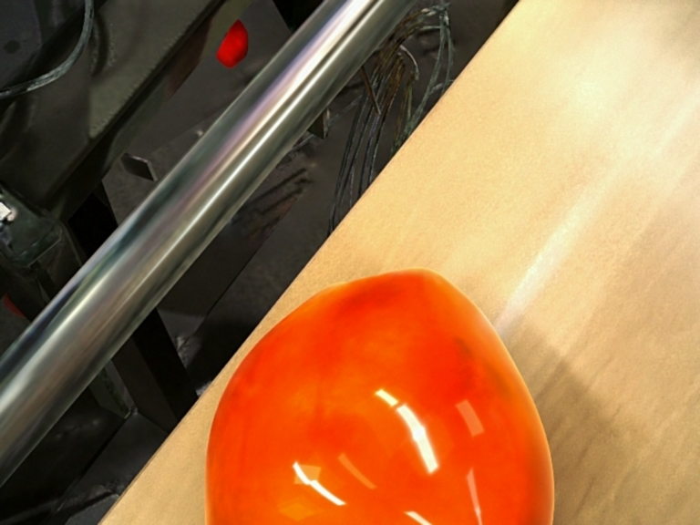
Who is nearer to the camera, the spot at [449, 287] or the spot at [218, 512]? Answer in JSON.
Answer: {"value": "spot at [218, 512]"}
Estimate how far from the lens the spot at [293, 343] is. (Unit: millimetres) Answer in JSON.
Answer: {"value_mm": 226}
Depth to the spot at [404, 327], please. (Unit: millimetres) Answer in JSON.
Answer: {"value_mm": 224}
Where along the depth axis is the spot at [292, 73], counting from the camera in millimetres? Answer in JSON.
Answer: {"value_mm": 358}
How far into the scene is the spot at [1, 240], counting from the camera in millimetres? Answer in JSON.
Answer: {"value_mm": 428}
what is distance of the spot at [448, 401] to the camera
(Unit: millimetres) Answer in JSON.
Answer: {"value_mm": 210}
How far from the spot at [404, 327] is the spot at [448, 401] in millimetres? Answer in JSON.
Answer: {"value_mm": 21}
